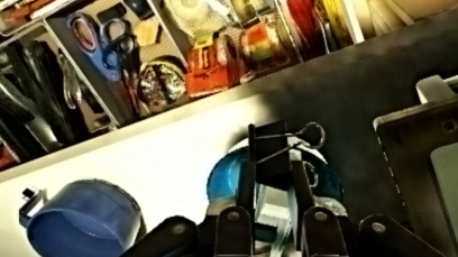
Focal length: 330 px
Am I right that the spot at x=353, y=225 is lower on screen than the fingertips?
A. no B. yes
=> B
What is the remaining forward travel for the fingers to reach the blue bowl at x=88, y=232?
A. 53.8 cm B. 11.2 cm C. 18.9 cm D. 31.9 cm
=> C
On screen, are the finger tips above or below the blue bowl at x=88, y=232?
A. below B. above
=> B
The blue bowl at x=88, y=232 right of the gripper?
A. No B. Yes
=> A
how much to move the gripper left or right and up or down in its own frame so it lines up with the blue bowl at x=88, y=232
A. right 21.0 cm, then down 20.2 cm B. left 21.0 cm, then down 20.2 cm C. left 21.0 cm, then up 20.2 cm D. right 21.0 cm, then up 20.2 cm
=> B
